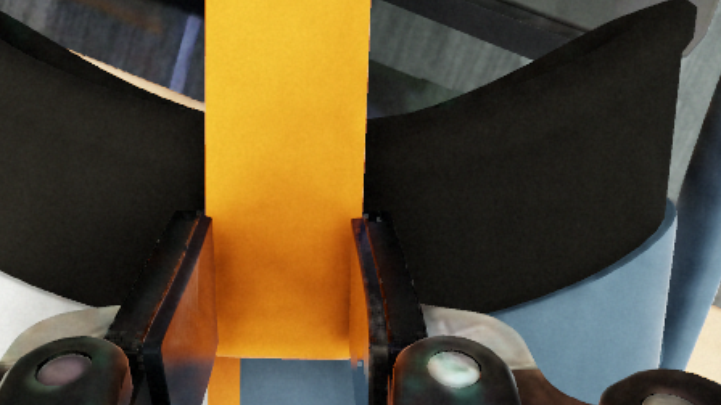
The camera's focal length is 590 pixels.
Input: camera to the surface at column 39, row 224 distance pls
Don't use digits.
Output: Ten centimetres
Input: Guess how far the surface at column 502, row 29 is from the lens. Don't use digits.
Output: Forty-nine centimetres
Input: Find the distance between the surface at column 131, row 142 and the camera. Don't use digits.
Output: Ten centimetres
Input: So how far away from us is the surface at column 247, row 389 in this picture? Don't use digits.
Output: Eleven centimetres
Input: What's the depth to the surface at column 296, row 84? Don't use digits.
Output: Nine centimetres
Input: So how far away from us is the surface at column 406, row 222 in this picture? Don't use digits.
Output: Eleven centimetres
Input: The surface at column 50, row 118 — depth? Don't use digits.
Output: Ten centimetres
